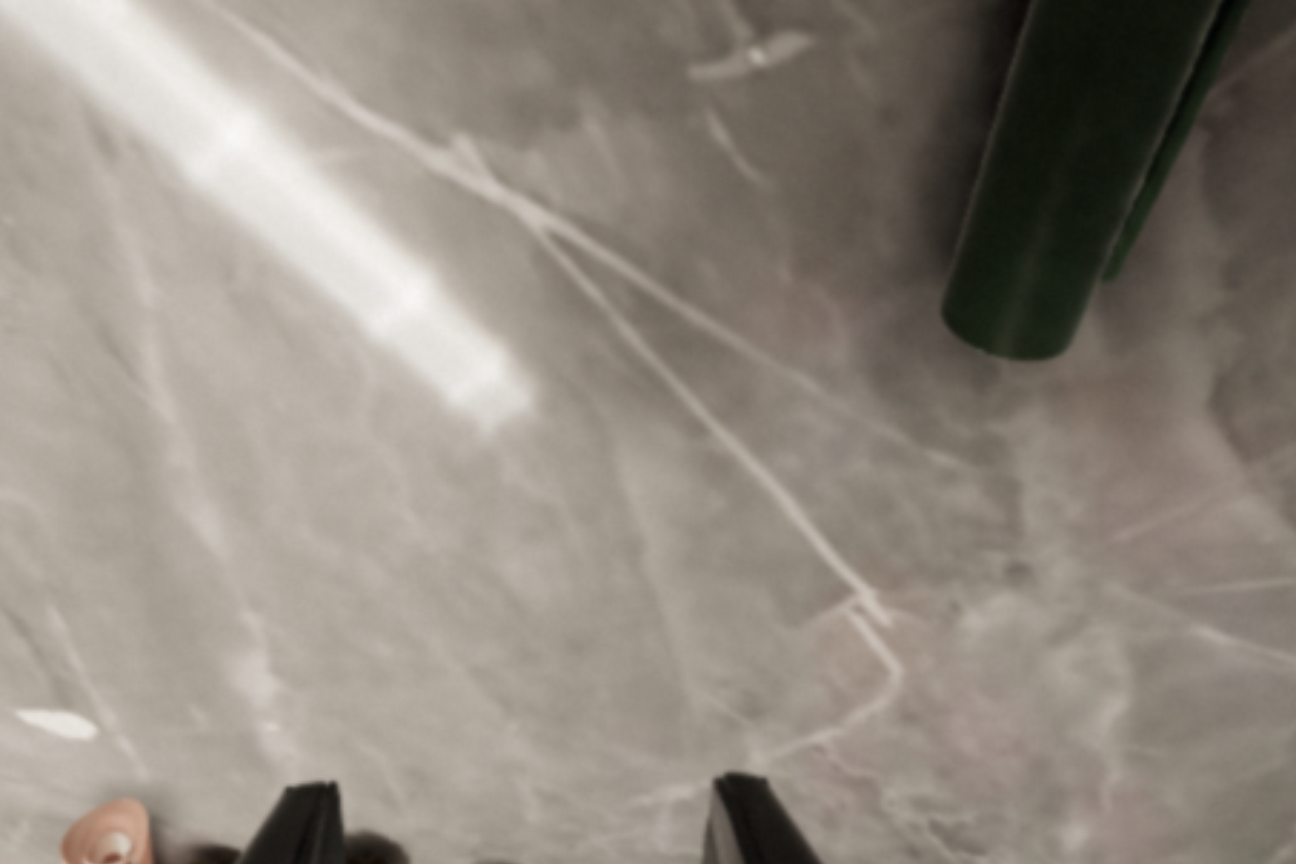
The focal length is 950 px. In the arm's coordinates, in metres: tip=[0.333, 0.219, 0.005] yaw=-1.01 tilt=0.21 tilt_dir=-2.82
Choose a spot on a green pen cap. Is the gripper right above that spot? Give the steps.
Green pen cap: at (1091, 55)
Spot straight below the gripper: (542, 476)
Gap right in the picture: about 0.044 m
Gap up in the picture: about 0.066 m
Picture right, in the arm's axes = (cos(yaw), sin(yaw)) = (cos(-1.01), sin(-1.01)) = (0.532, -0.847)
Picture up, in the arm's axes = (-sin(yaw), cos(yaw)) = (0.847, 0.532)
Move = gap right * picture right + gap up * picture up = 0.044 * (0.532, -0.847) + 0.066 * (0.847, 0.532) = (0.079, -0.002) m
Goal = tip + move = (0.333, 0.219) + (0.079, -0.002) = (0.412, 0.217) m
Length of the move = sqrt(0.079^2 + (-0.002)^2) = 0.079 m
Lined up (within 0.02 m)? 0.079 >= 0.02, so no
